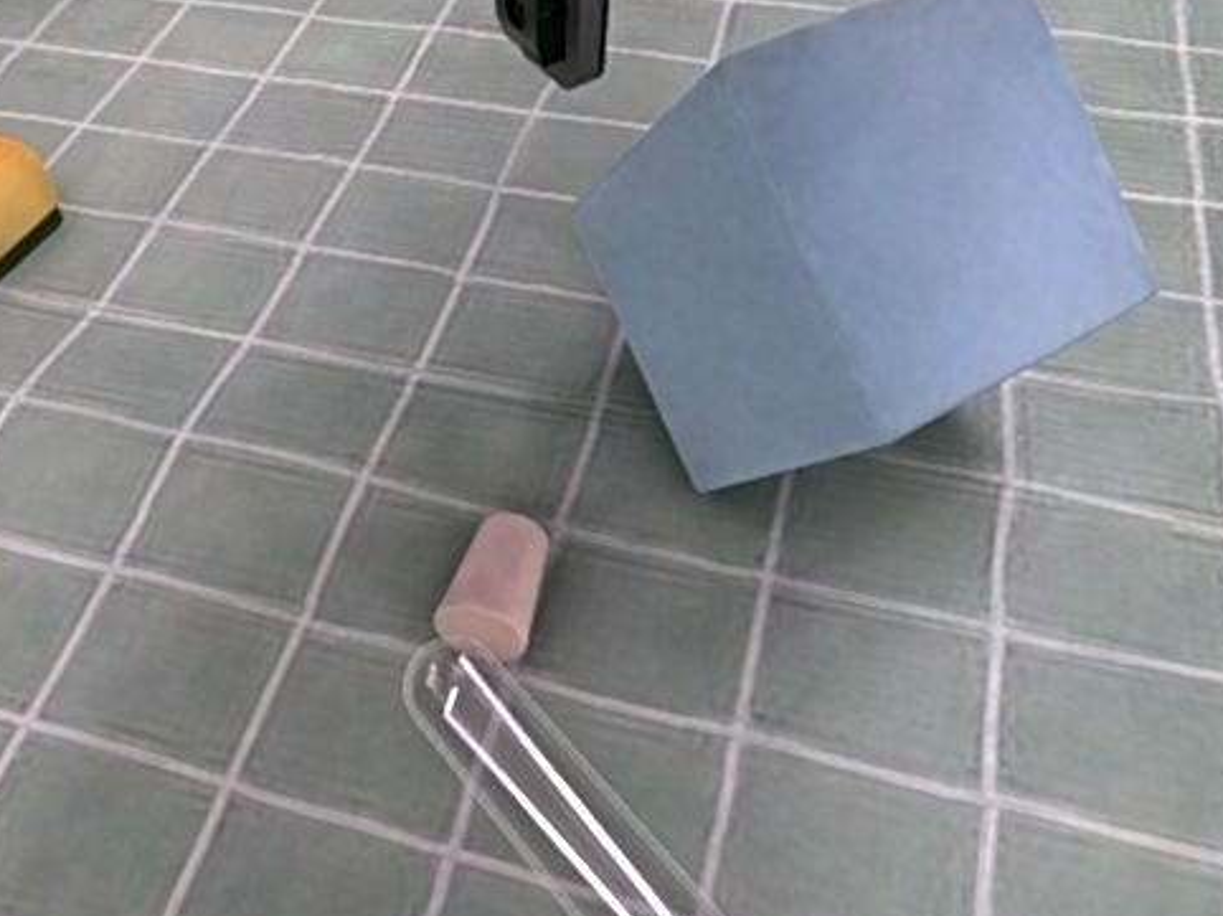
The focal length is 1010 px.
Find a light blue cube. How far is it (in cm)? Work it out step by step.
Position in the image: (765, 234)
Endpoints: (772, 38), (942, 413)
Size in the image = sqrt((942 - 772)**2 + (413 - 38)**2) = 412 px
True size ~ 6.9 cm
Depth = focal length * true size / size in the image = 1010 * 6.9 / 412 = 16.9 cm
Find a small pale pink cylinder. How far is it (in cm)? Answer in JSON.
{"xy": [465, 612], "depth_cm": 20.3}
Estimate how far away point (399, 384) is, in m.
0.259
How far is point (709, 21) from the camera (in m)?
0.342
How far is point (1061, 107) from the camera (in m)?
0.185
